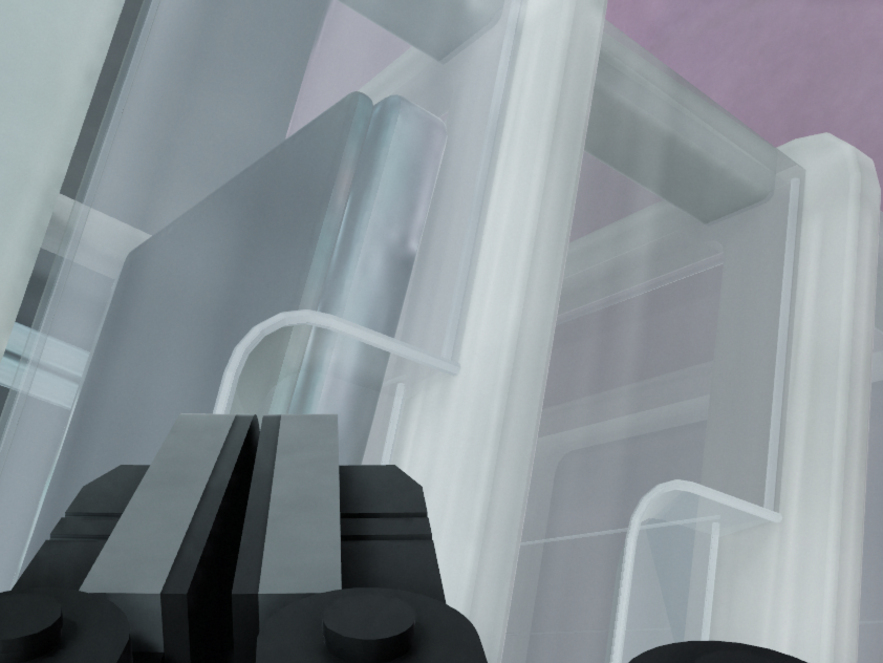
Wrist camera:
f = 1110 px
gap fingertips the surface at (788, 649)	95 mm
TCP to the surface at (78, 85) along tool axis	34 mm
horizontal and vertical end effector correction for the surface at (78, 85)	left: 21 mm / up: 38 mm
